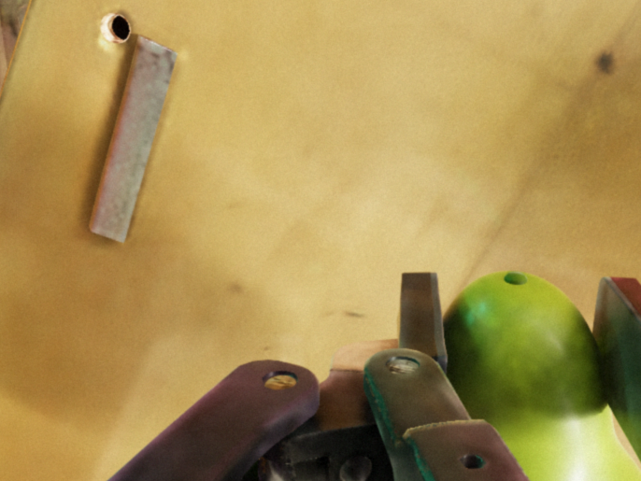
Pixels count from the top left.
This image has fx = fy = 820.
How much do the fingers need to go left or right to get in line with the small flat strip at pixel (124, 171)? In m, please. left by 0.099
Distance of the small flat strip at pixel (124, 171) from the lens? In m, please. 0.230
